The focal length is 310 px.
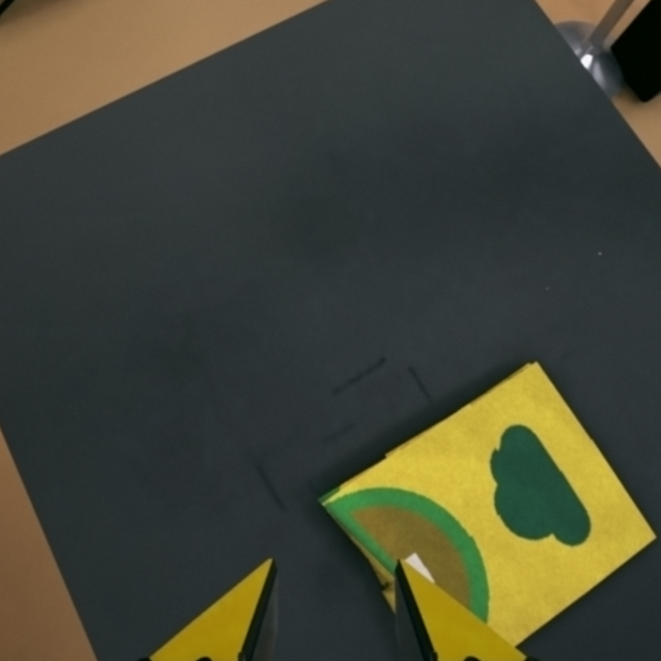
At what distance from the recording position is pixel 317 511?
0.867 feet

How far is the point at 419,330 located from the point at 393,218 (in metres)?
0.12

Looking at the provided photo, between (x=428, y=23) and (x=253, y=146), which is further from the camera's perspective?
(x=428, y=23)

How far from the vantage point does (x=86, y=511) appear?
0.872ft

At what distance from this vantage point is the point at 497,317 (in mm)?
290

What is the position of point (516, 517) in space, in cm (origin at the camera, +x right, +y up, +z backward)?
(14.8, -14.9, -24.2)

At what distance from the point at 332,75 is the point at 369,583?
0.49 meters

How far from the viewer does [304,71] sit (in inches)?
13.21

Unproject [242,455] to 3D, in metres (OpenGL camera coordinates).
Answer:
(-0.077, -0.110, -0.272)

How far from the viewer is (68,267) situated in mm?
301

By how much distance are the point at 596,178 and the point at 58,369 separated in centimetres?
55.7

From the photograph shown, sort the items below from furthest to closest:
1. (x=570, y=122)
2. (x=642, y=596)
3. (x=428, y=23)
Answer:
1. (x=428, y=23)
2. (x=570, y=122)
3. (x=642, y=596)

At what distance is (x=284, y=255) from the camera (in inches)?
11.88

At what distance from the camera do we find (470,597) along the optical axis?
0.23 m

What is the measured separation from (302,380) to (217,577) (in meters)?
0.18

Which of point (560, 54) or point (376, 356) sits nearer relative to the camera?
point (376, 356)

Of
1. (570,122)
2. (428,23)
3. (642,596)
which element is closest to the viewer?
(642,596)

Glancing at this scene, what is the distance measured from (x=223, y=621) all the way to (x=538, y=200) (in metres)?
0.39

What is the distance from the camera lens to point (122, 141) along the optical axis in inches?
12.72

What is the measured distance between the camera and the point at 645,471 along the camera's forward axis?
10.52 inches

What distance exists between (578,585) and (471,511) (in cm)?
9.6

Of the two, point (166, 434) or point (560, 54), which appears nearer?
point (166, 434)

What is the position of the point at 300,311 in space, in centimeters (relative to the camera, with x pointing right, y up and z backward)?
(-2.8, 1.8, -29.3)
